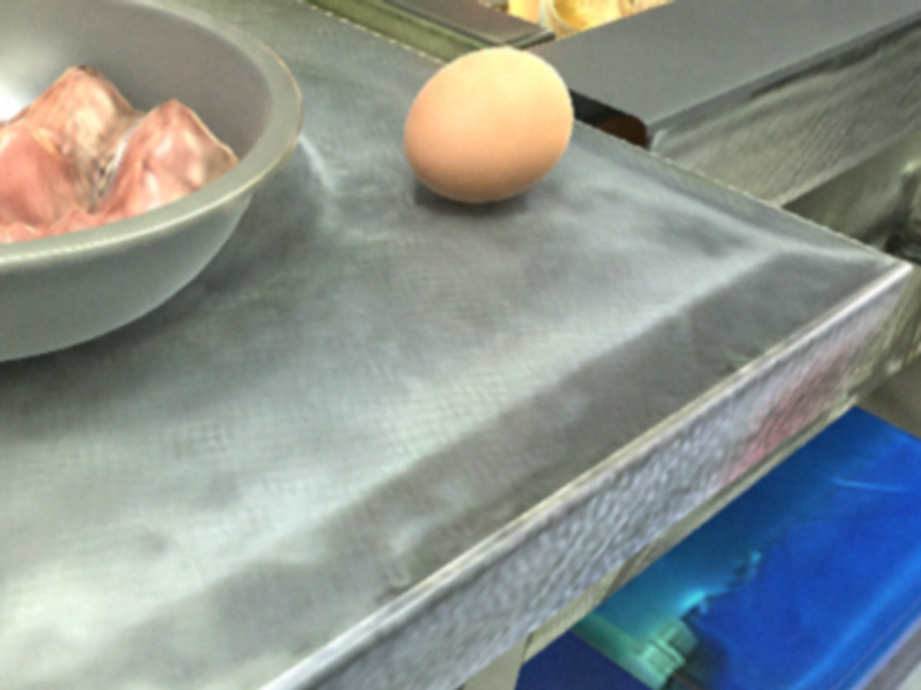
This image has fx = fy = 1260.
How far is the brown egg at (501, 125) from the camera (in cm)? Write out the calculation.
Real size ≈ 4.8 cm
Edge pixels: (404, 125), (571, 125)
Size in pixels = 571 - 404 = 167 px
Distance = focal length · real size / size in pixels = 1260 · 4.8 / 167 = 36.2 cm
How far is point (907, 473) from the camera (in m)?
1.279
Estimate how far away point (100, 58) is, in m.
0.363
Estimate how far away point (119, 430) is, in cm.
27.6
